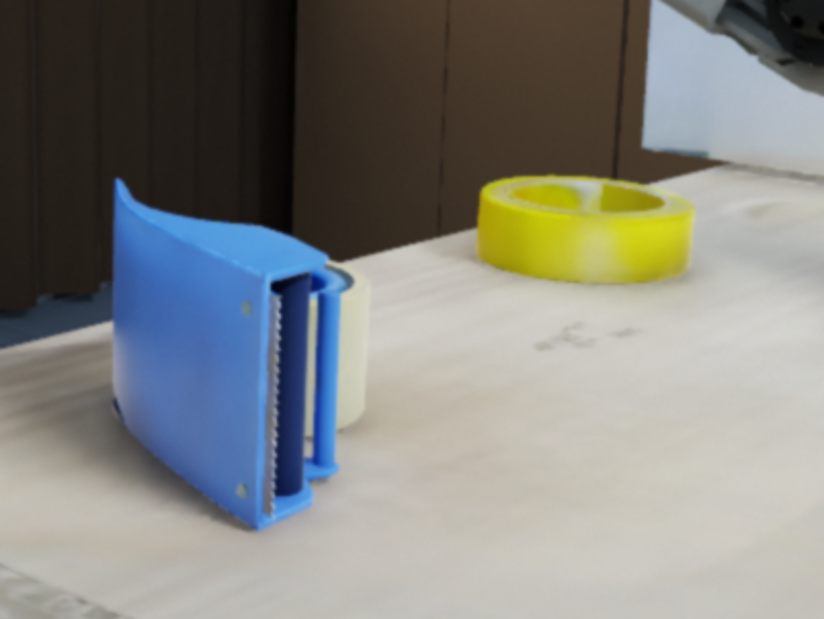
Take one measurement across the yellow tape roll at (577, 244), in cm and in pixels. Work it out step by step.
Real size ≈ 10.4 cm
Edges: (477, 222), (692, 237)
Apparent size = √((692 − 477)² + (237 − 222)²) = 216 px
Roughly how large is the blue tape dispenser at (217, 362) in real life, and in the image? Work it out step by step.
Real size ≈ 8.1 cm
Edges: (180, 476), (262, 226)
Apparent size = √((262 − 180)² + (476 − 226)²) = 263 px
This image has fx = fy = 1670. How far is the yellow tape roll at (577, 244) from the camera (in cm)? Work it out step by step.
Distance = focal length × real size / apparent size = 1670 × 10.4 / 216 = 80.4 cm
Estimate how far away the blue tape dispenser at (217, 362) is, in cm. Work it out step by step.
Distance = focal length × real size / apparent size = 1670 × 8.1 / 263 = 51.4 cm
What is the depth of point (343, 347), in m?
0.555
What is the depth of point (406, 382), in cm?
62.7
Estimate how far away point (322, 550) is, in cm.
46.9
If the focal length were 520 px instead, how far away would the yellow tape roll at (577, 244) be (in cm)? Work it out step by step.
Distance = focal length × real size / apparent size = 520 × 10.4 / 216 = 25.0 cm
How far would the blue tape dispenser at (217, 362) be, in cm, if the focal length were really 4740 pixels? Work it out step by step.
Distance = focal length × real size / apparent size = 4740 × 8.1 / 263 = 146.0 cm
